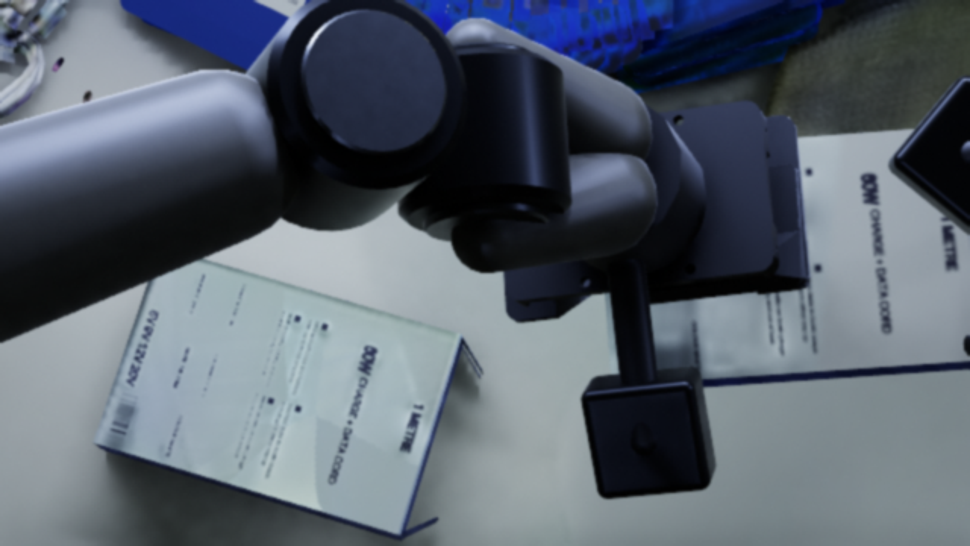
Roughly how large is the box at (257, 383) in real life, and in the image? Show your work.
Real span ≈ 15.3 cm
Edges: (126, 344), (434, 437)
Apparent span = √((434 − 126)² + (437 − 344)²) = 322 px
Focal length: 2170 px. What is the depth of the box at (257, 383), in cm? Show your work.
Depth = focal length × real span / apparent span = 2170 × 15.3 / 322 = 103.1 cm
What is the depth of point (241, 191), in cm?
64.2
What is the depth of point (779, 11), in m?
1.051
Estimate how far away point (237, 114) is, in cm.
64.3
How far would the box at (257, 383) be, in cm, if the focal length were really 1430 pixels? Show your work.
Depth = focal length × real span / apparent span = 1430 × 15.3 / 322 = 67.9 cm
